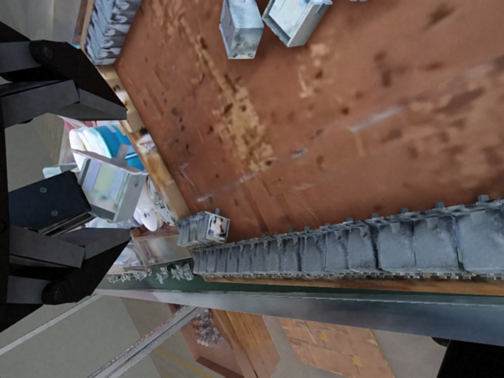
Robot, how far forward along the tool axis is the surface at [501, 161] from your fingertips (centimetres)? 2.9 cm
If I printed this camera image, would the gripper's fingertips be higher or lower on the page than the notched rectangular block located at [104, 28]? Lower
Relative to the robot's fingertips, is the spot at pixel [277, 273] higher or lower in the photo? Lower
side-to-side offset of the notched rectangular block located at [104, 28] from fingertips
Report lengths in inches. 4.6 in to the left
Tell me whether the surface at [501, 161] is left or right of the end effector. Right
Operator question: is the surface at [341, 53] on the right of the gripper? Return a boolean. True
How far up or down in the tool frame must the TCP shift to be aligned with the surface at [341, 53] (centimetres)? 8.5 cm up
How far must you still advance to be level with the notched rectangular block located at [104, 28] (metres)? 0.182 m
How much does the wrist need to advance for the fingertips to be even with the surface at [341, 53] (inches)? 2.4 in
